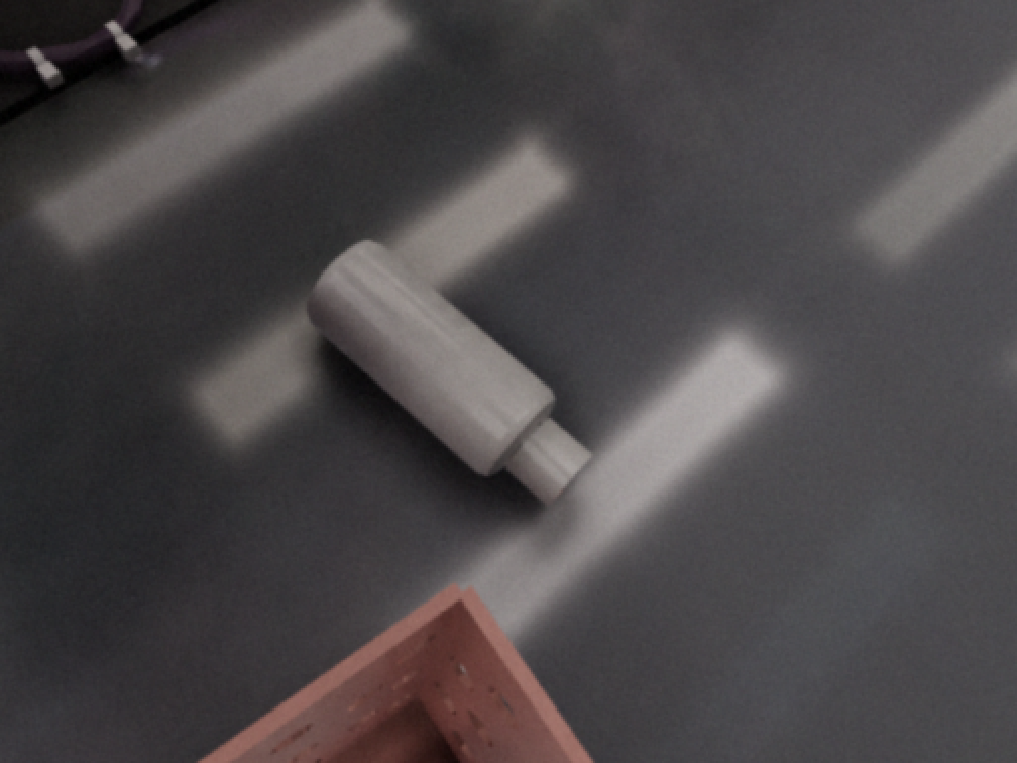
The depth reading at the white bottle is 23.1 centimeters.
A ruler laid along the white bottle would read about 8.4 centimeters.
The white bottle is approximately 2.9 centimeters in width.
